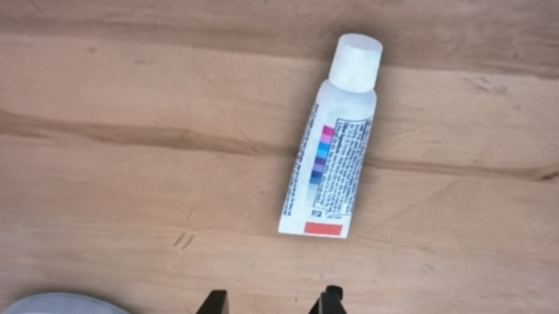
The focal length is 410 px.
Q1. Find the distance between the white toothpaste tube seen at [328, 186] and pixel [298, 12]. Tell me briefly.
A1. Straight line: 7.1 cm.

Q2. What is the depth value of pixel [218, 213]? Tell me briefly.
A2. Looks like 20.8 cm.

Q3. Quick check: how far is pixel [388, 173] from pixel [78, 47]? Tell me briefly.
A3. Somewhere around 14.1 cm.

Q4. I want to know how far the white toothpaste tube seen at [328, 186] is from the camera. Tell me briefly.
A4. Depth: 17.6 cm.

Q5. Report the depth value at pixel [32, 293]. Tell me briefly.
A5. Its depth is about 25.4 cm.

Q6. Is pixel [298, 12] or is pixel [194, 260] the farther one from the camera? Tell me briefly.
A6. Pixel [194, 260] is more distant.

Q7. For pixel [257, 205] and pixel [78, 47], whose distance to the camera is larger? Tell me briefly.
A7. I think pixel [257, 205].

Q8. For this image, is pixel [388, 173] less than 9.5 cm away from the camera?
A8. Nope.

